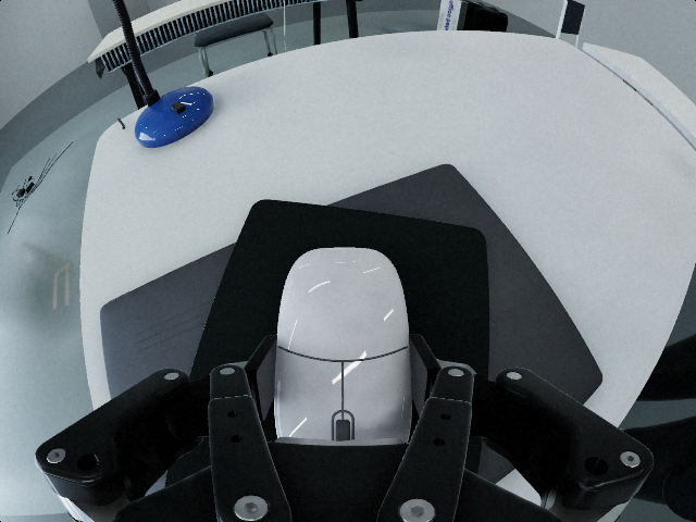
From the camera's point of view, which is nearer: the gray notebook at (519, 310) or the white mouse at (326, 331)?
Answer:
The white mouse is nearer.
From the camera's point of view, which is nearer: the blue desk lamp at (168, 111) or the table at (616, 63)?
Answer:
The blue desk lamp is nearer.
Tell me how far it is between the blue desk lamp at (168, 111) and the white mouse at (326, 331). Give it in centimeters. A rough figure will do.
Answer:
Around 31 cm.
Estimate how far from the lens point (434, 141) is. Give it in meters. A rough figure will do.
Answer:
0.27 m, roughly.
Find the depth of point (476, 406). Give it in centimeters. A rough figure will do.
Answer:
Approximately 8 cm.
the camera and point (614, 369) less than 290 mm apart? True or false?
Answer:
true
